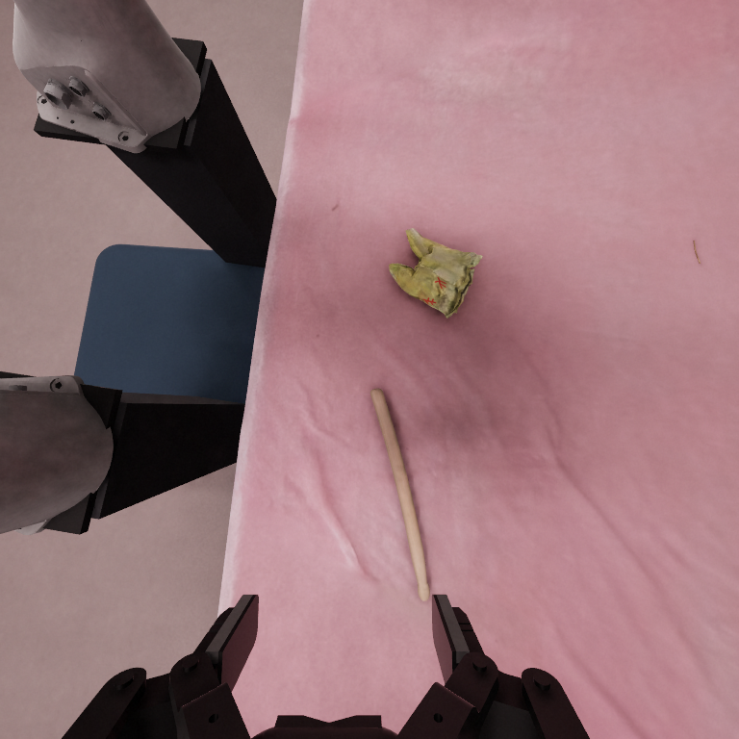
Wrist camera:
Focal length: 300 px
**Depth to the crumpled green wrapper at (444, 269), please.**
approximately 360 millimeters

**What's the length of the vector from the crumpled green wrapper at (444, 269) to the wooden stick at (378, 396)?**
approximately 170 millimeters

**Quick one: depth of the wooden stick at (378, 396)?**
approximately 360 millimeters

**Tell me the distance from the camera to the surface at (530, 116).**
approximately 419 millimeters

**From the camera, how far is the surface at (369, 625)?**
approximately 344 millimeters

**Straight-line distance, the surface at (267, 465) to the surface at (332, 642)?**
approximately 210 millimeters

